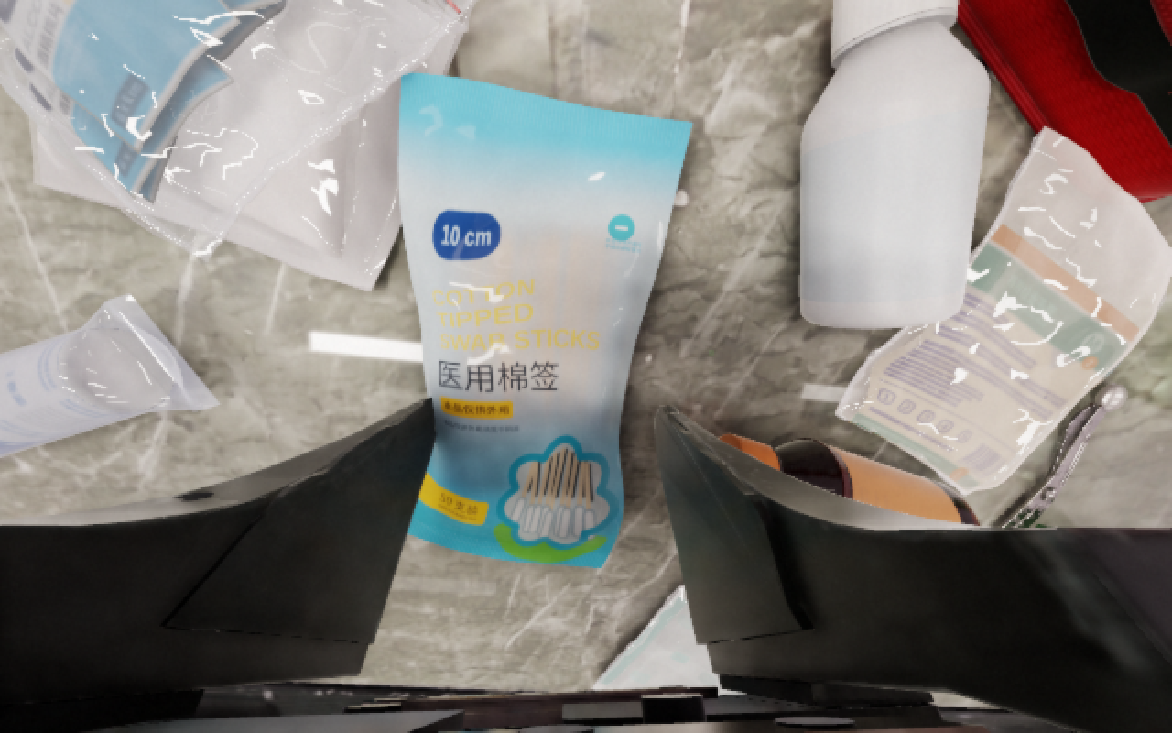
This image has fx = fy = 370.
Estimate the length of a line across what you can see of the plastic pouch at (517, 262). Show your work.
Actual size: about 17.5 cm
Opposite edges: (467, 553), (547, 97)
Size in pixels = sqrt((547 - 467)^2 + (553 - 97)^2) = 463 px
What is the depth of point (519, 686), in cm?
20.5
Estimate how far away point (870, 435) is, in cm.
17.2
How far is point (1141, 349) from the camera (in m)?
0.166
